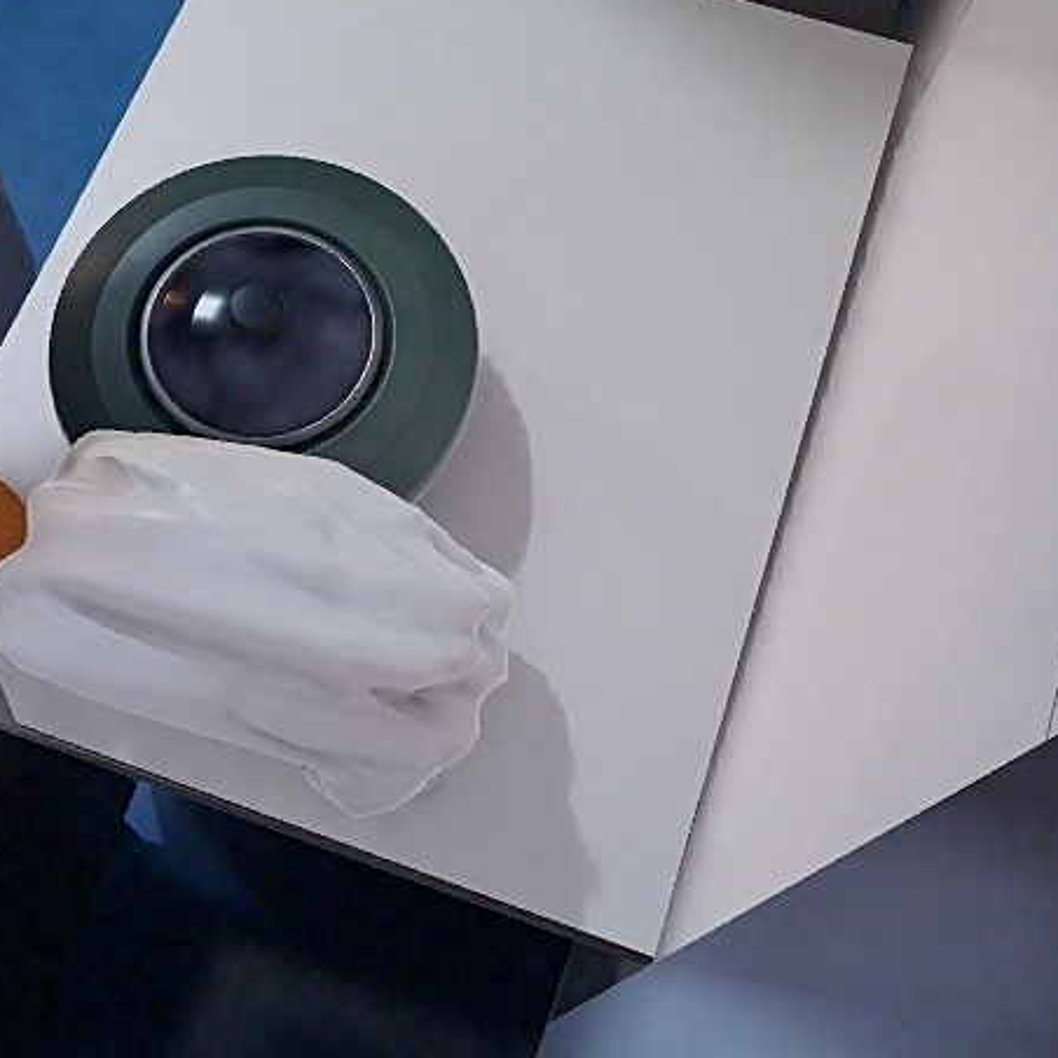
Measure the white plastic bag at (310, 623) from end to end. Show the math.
Real size ≈ 27.4 cm
Endpoints: (28, 499), (483, 699)
Apparent size = √((483 − 28)² + (699 − 499)²) = 497 px
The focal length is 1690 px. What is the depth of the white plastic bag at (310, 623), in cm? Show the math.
Depth = focal length × real size ÷ apparent size = 1690 × 27.4 ÷ 497 = 93.2 cm
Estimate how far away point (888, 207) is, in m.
1.12
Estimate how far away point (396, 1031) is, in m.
1.78
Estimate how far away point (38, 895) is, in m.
1.49
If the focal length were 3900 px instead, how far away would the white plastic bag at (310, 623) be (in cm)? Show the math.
Depth = focal length × real size ÷ apparent size = 3900 × 27.4 ÷ 497 = 215.0 cm
